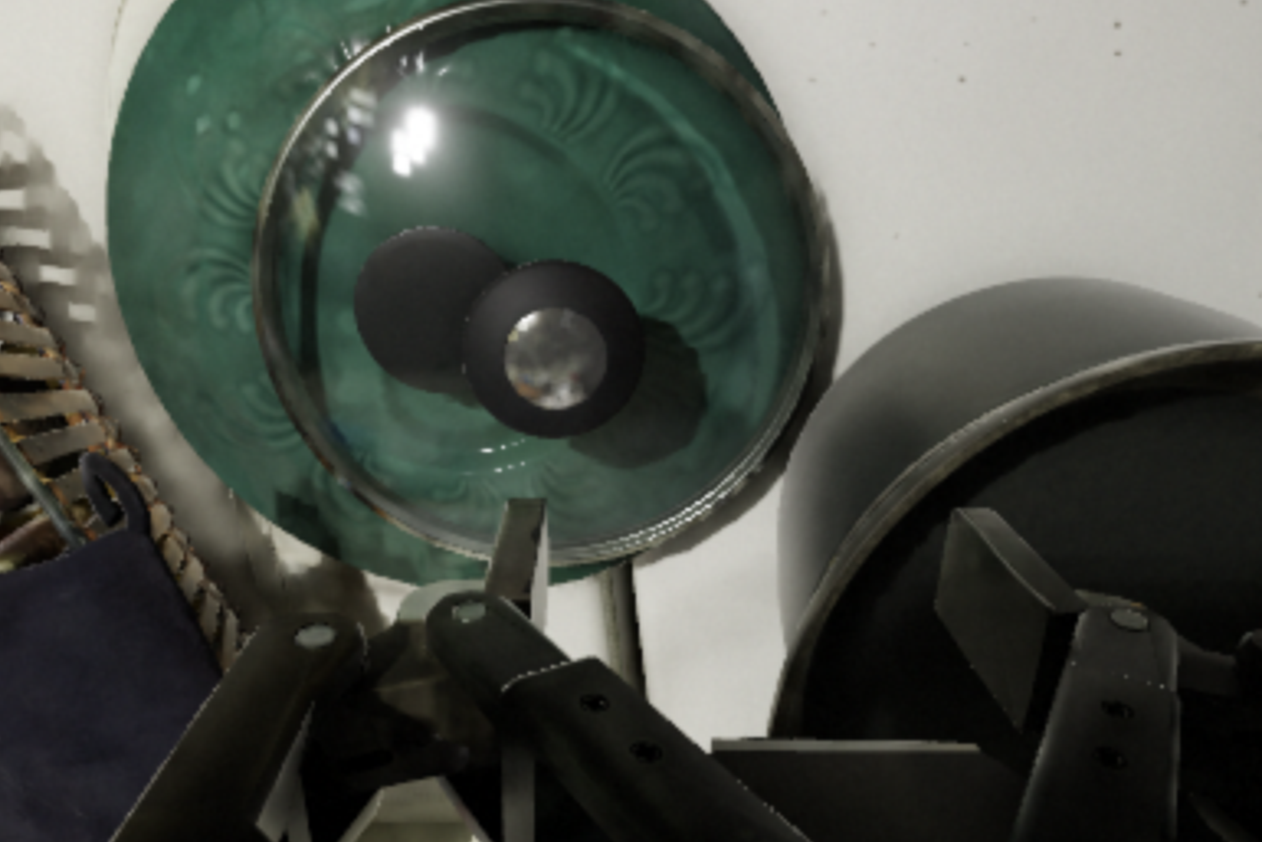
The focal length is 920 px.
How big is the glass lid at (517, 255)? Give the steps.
True size ~ 18.6 cm
Edges: (334, 72), (746, 484)
Size in the image = sqrt((746 - 334)**2 + (484 - 72)**2) = 583 px
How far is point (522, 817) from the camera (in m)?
0.100
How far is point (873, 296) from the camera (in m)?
0.329
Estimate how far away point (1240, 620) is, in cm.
25.1
